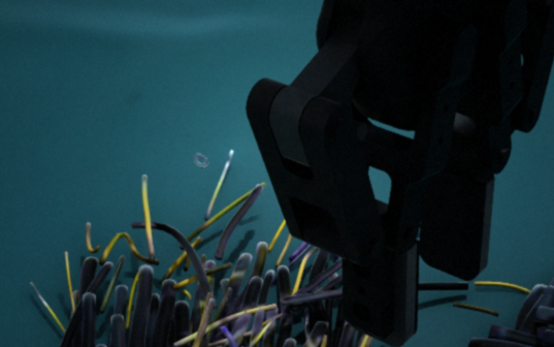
The distance between the lens and the spot at (11, 33) is 799 mm.
Looking at the spot at (175, 32) and the spot at (327, 229), what sits nearer the lens is the spot at (327, 229).
Measured point to point, the spot at (105, 111) and the spot at (270, 39) are 125 mm apart.
The camera's distance to the spot at (497, 338) is greater than its distance to the spot at (481, 102) by 150 mm.
